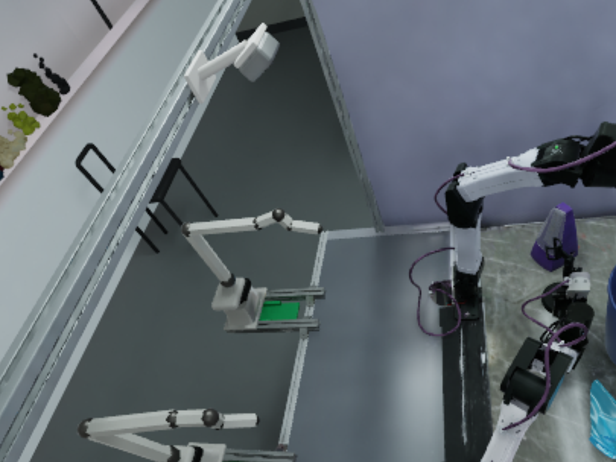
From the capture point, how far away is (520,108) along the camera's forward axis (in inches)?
46.47

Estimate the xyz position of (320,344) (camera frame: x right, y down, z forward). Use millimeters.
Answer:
(40, 357, 1391)

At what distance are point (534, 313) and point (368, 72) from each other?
2.621 ft

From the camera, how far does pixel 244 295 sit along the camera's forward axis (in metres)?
1.44

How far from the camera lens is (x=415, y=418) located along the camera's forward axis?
1139 mm

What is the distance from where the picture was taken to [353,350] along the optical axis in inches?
52.66

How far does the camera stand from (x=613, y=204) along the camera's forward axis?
4.462 feet

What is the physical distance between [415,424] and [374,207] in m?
0.71

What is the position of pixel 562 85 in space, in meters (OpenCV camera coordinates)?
(0.630, -0.356, 1.114)

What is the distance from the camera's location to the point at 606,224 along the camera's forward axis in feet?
4.40

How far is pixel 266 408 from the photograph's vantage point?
2.14 m

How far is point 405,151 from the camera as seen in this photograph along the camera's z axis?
1352 millimetres

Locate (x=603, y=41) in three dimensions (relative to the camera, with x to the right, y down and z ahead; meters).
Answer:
(0.669, -0.425, 1.020)

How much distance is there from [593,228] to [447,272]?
0.47m

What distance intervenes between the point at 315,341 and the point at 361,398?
0.815 ft

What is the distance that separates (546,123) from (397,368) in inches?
30.76

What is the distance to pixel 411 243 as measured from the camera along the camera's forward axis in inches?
60.44

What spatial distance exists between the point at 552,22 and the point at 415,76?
1.050ft

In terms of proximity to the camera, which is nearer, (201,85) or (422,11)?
(201,85)
